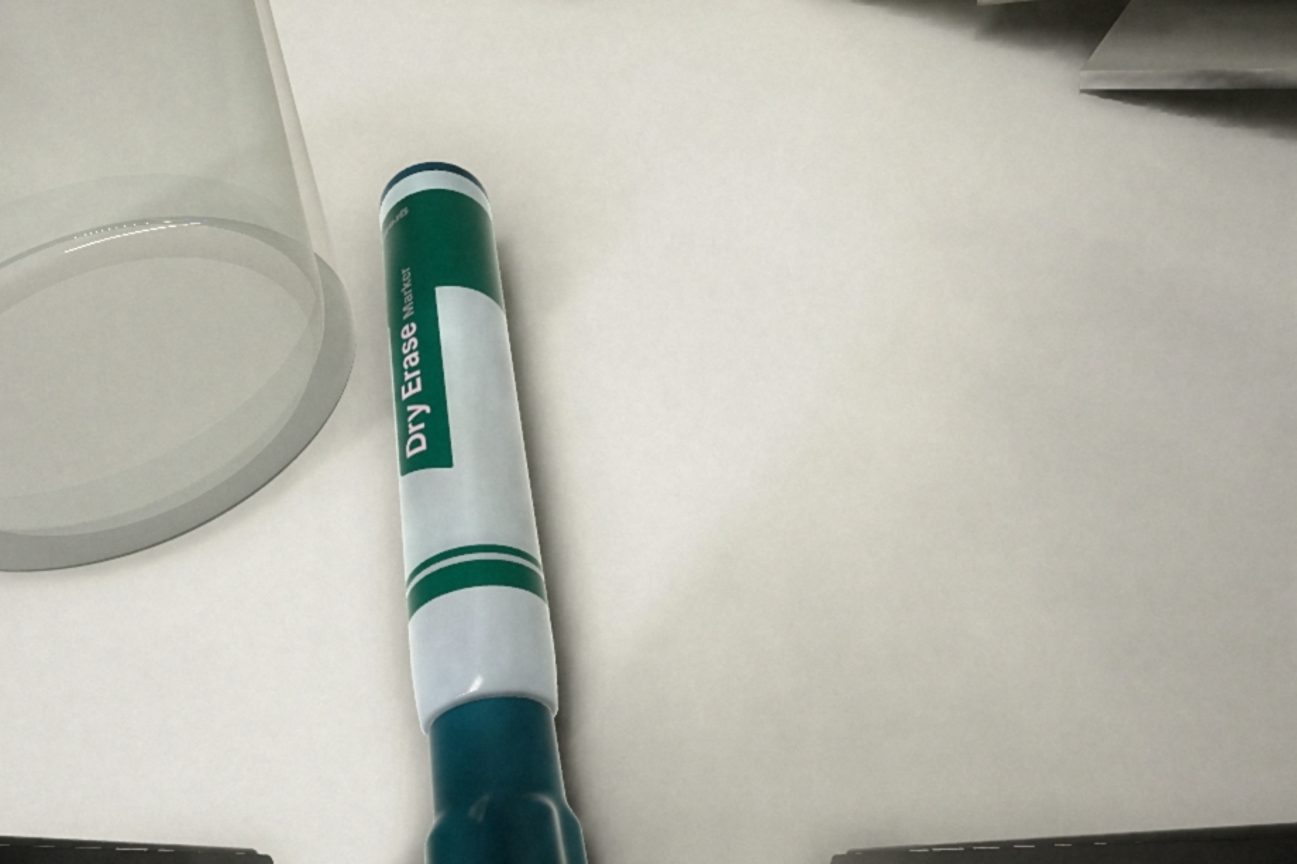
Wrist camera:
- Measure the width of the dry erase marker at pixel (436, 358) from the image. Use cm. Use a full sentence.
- The dry erase marker at pixel (436, 358) is roughly 1.7cm across.
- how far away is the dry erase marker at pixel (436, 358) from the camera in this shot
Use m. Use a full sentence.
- The depth of the dry erase marker at pixel (436, 358) is 0.125m.
